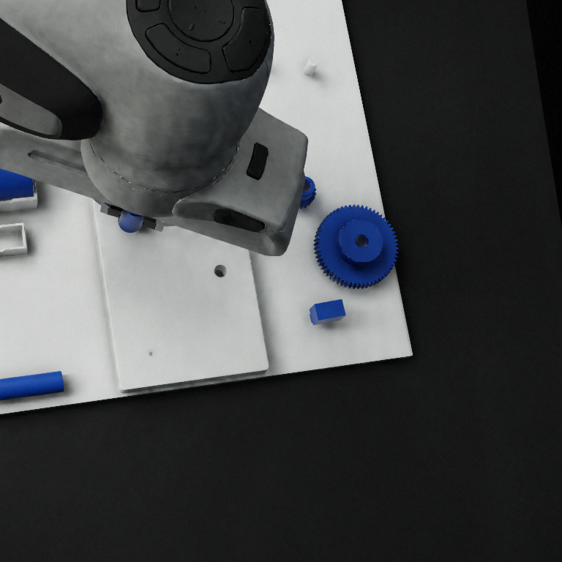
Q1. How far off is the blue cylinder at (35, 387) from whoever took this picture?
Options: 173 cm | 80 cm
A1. 80 cm

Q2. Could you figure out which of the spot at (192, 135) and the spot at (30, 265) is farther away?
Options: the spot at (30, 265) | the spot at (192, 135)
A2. the spot at (30, 265)

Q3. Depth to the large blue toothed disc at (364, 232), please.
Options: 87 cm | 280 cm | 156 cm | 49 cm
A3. 87 cm

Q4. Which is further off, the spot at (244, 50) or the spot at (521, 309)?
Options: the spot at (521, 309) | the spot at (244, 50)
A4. the spot at (521, 309)

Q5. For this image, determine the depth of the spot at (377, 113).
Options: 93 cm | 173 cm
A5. 93 cm

